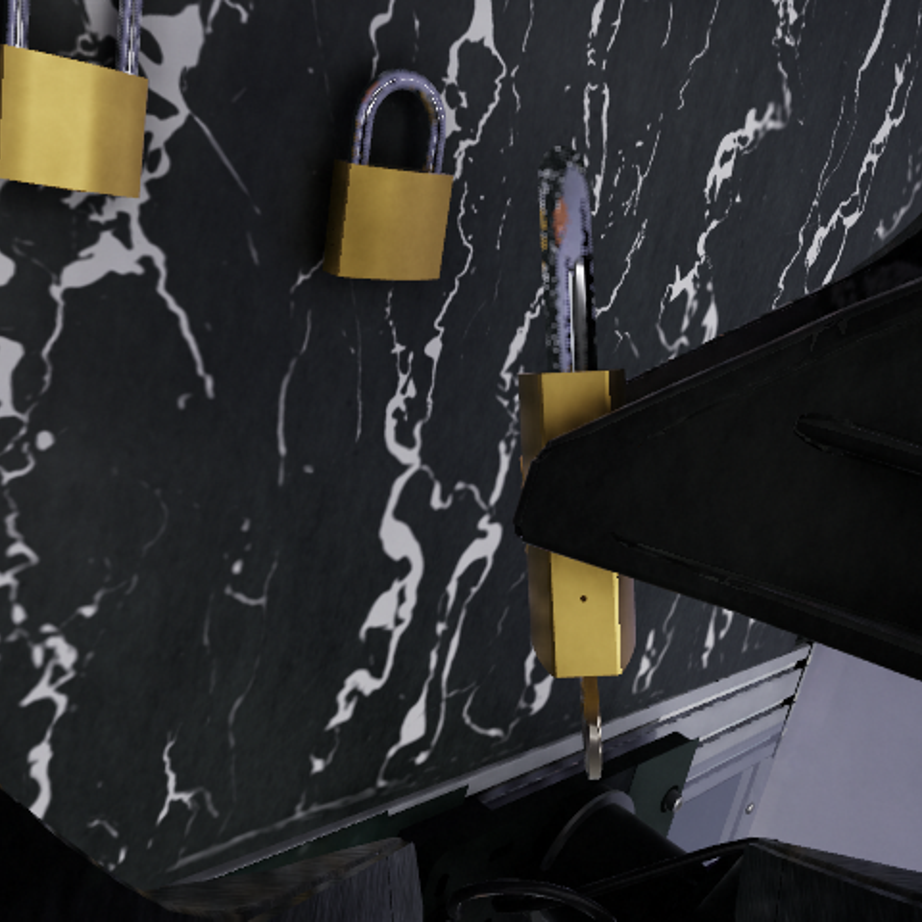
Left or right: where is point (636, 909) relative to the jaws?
To line up with point (636, 909), the gripper must shift right.

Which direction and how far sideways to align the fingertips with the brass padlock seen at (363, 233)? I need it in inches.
The lateral offset of the brass padlock seen at (363, 233) from the gripper fingertips is 2.1 in left.

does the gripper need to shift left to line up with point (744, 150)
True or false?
False

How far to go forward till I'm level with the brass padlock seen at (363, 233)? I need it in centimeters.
The forward distance from the fingertips along the tool axis to the brass padlock seen at (363, 233) is 19.2 cm.

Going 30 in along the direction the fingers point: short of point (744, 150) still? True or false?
False

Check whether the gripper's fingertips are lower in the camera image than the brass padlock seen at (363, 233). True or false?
True.

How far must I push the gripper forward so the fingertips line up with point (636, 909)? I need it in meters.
For the fingertips to be even with point (636, 909), the arm must advance 0.222 m.

